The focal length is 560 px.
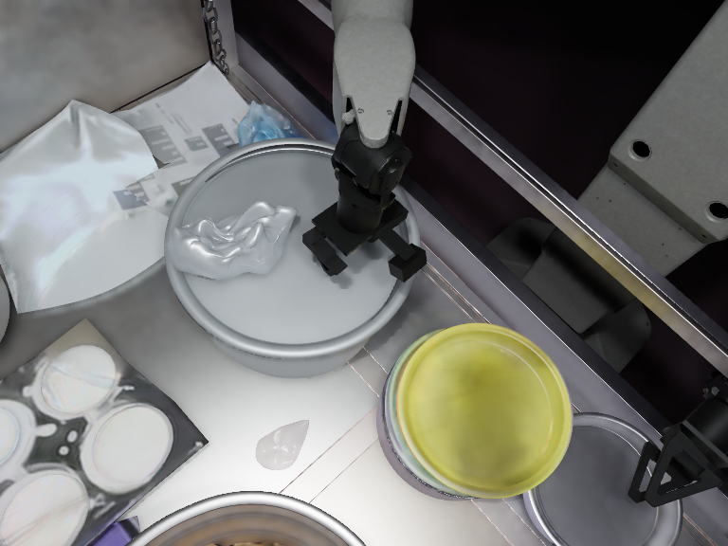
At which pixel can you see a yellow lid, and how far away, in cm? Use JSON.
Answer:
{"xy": [486, 374], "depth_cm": 86.0}

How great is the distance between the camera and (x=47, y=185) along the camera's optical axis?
1.045m

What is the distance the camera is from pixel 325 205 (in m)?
0.903

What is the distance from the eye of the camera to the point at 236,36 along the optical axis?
3.886ft

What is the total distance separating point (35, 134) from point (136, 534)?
742mm

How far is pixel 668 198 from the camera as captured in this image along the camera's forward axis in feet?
2.399

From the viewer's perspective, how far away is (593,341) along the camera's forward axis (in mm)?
1436

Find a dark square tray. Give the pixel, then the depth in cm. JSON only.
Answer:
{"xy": [38, 440], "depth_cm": 83.9}

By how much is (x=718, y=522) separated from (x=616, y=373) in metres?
0.283

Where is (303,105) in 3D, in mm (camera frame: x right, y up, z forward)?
(-122, 340, 1140)

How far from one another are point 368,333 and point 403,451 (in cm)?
18.6

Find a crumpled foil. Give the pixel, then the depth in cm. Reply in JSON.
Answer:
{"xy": [245, 243], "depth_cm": 78.3}

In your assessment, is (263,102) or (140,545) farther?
(263,102)

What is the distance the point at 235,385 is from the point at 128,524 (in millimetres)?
251

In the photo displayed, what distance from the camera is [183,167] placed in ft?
3.628

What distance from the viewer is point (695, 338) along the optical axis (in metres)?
0.659

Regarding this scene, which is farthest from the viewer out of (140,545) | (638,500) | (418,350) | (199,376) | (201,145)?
(201,145)

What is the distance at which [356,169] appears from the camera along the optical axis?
1.952ft

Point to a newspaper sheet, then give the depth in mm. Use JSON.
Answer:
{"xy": [163, 131], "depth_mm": 1147}

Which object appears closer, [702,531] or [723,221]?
[723,221]

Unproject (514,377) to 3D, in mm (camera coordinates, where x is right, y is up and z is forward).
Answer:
(231, -161, 861)
